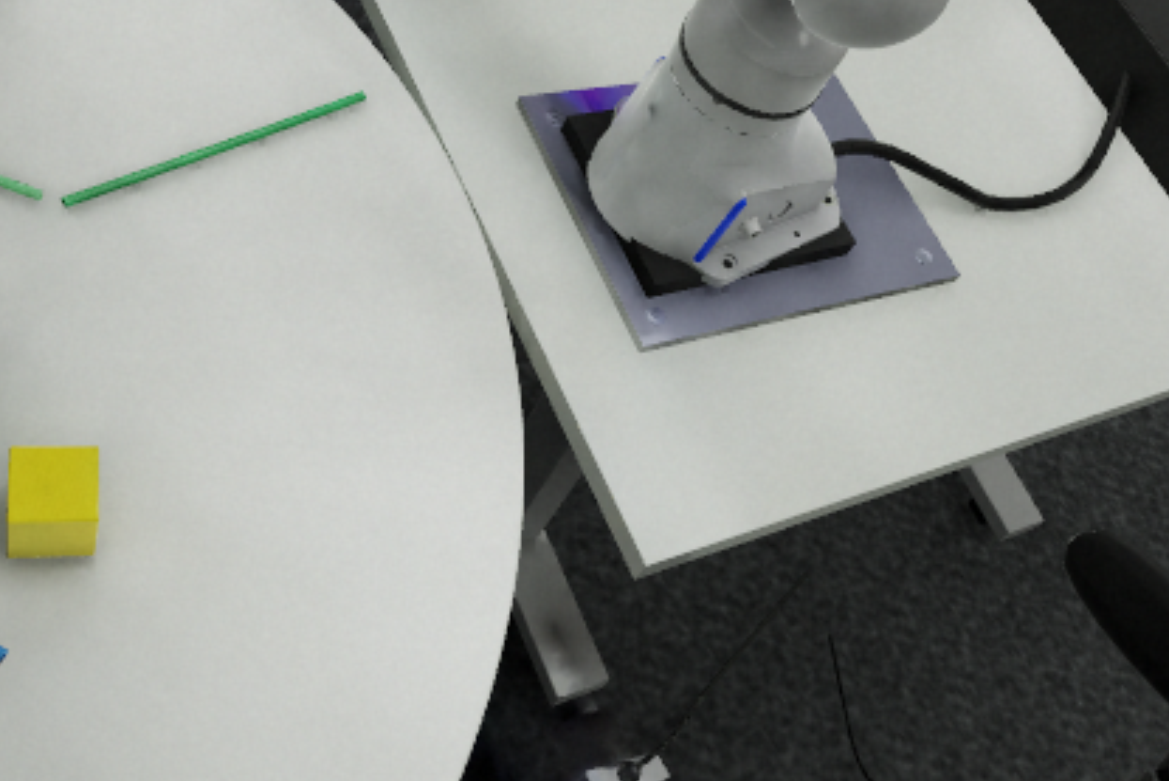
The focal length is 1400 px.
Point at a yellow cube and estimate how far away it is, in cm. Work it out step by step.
Location: (57, 514)
Opposite edges: (52, 445), (52, 555)
Span in the image = 555 - 445 = 110 px
True span ≈ 6.6 cm
Depth = focal length * true span / span in the image = 1400 * 6.6 / 110 = 84.0 cm
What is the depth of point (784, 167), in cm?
106.9
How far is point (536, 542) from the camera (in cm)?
168.3
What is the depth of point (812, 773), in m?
1.741
